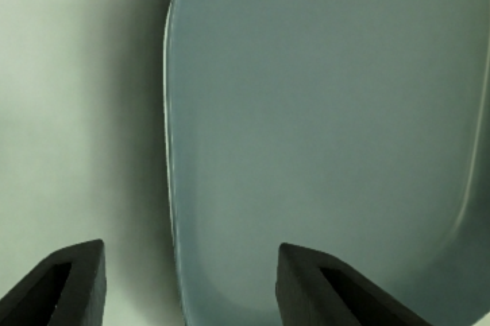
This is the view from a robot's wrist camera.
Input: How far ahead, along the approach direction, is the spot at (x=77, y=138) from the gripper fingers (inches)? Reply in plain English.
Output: Something like 1.8 inches.
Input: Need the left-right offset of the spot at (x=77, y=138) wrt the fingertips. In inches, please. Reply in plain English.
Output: Should be 1.0 inches to the left.
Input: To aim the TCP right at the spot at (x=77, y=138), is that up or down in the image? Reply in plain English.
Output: Up from the camera's view.
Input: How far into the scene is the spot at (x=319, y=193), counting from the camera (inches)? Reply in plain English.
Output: 6.1 inches, roughly.
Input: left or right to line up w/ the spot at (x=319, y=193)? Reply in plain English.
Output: Should be right.
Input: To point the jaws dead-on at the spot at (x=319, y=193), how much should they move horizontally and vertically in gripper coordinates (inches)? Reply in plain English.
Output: You'd move 1.5 inches to the right and 0.5 inches down.
